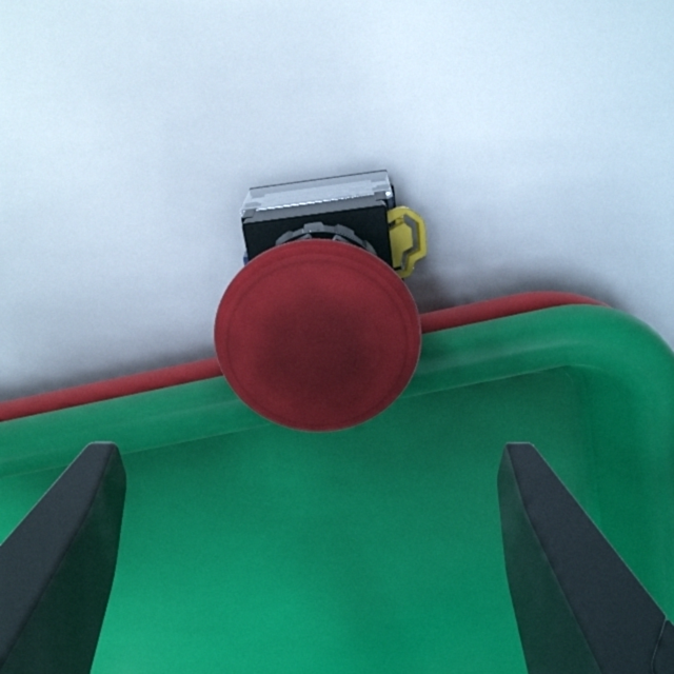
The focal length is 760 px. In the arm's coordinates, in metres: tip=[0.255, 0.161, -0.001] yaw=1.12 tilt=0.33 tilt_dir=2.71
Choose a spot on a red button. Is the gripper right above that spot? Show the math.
Red button: pixel (298, 317)
Spot straight below the gripper: (315, 404)
Offset right in the image ≈ -0.003 m
Offset up in the image ≈ 0.017 m
Image right, in the arm's axes = (cos(yaw), sin(yaw)) = (cos(1.12), sin(1.12)) = (0.436, 0.900)
Image up, in the arm's axes = (-sin(yaw), cos(yaw)) = (-0.900, 0.436)
Move = offset right · image right + offset up · image up = -0.003 · (0.436, 0.900) + 0.017 · (-0.900, 0.436) = (-0.017, 0.005) m
Goal = tip + move = (0.255, 0.161) + (-0.017, 0.005) = (0.238, 0.166) m
Length of the move = √((-0.017)² + 0.005²) = 0.018 m
Lined up (within 0.02 m)? 0.018 < 0.02, so yes
